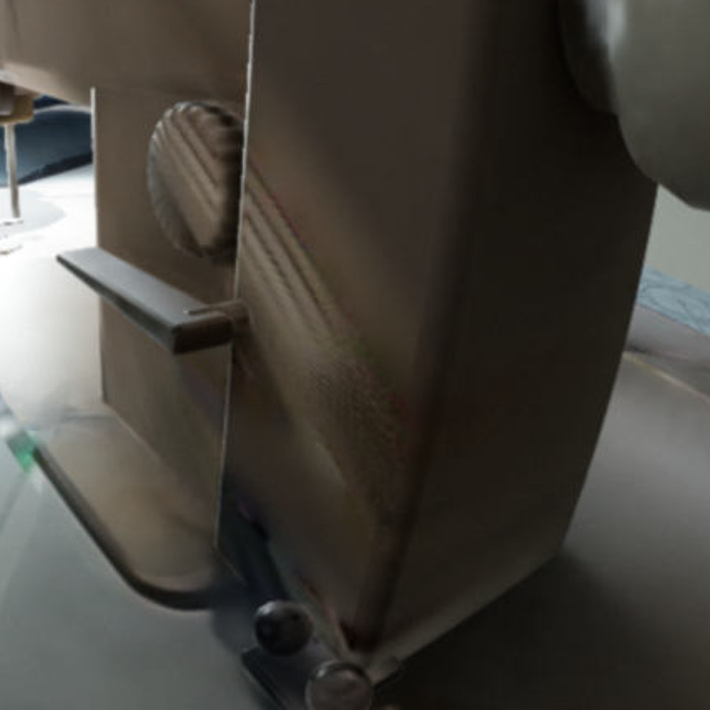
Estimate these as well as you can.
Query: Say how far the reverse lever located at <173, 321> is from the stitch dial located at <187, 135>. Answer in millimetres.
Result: 52
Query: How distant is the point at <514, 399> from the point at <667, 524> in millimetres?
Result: 141
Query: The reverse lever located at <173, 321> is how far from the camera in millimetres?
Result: 165
